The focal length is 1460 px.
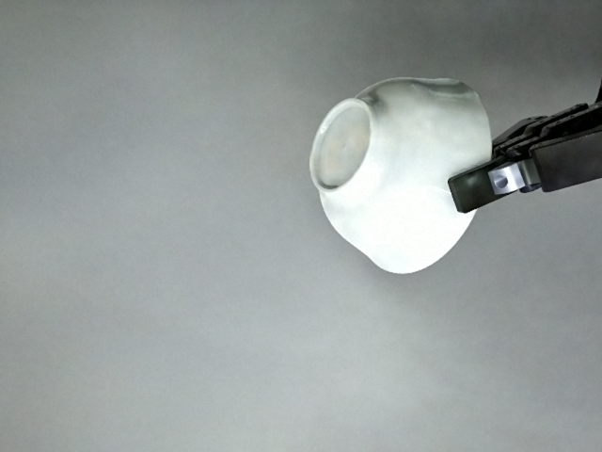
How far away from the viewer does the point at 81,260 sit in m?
0.944

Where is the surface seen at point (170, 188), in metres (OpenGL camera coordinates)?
(-0.087, 0.025, -0.980)

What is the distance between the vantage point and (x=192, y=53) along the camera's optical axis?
1058 millimetres

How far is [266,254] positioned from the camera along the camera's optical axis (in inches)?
37.23

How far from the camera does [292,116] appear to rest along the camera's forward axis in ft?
3.345

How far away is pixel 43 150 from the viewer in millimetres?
1002

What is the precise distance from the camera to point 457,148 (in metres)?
0.849

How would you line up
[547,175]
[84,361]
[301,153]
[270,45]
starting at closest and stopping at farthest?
[547,175]
[84,361]
[301,153]
[270,45]

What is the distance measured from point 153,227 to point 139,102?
11.3 cm

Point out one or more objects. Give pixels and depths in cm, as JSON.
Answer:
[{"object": "white bowl", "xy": [412, 126], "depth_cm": 84.8}]

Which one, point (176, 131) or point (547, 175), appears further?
point (176, 131)

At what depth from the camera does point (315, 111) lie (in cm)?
102.2

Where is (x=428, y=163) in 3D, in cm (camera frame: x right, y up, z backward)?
(7.4, 3.6, -84.2)

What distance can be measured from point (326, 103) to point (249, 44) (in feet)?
0.263

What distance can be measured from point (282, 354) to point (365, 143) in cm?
14.3

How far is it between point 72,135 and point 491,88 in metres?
0.296

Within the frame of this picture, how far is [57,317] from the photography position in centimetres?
91.7
